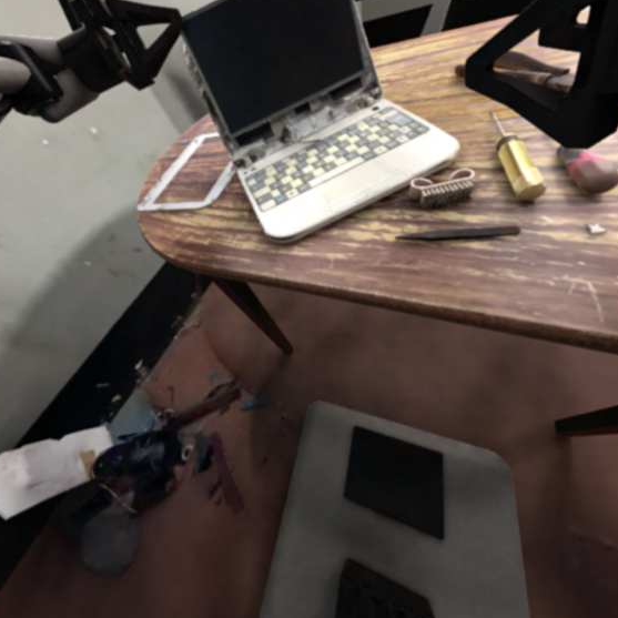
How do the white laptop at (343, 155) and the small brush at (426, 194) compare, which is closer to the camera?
the small brush
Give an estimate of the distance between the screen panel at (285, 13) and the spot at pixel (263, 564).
1202 millimeters
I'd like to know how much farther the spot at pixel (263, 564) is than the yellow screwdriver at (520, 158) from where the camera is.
535 millimeters
